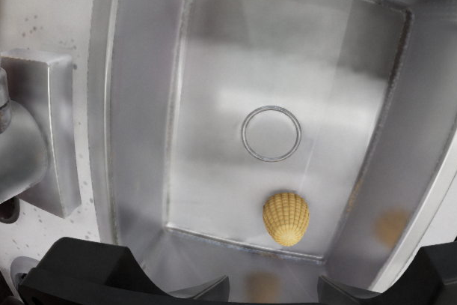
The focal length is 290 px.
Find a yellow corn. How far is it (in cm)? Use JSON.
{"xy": [285, 228], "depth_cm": 18.2}
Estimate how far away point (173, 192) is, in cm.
21.7
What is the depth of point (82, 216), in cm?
15.2
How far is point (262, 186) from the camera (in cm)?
20.9
